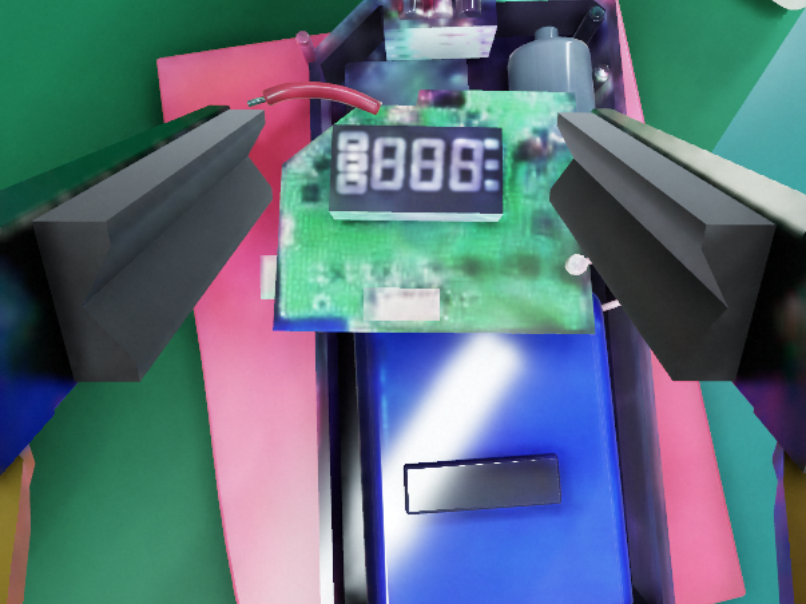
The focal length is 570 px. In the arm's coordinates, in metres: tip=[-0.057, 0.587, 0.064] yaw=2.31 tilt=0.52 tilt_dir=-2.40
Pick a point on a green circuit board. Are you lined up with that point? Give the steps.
Green circuit board: at (428, 247)
Going straight down, the gripper lands at: (412, 169)
Error right in the image ≈ 0.004 m
Error up in the image ≈ -0.019 m
Image right, in the arm's axes = (cos(yaw), sin(yaw)) = (cos(2.31), sin(2.31)) = (-0.674, 0.739)
Image up, in the arm's axes = (-sin(yaw), cos(yaw)) = (-0.739, -0.674)
Move = error right * image right + error up * image up = 0.004 * (-0.674, 0.739) + (-0.019) * (-0.739, -0.674) = (0.011, 0.016) m
Goal = tip + move = (-0.057, 0.587) + (0.011, 0.016) = (-0.046, 0.603) m
Length of the move = sqrt(0.011^2 + 0.016^2) = 0.019 m
Lined up (within 0.02 m)? 0.019 < 0.02, so yes
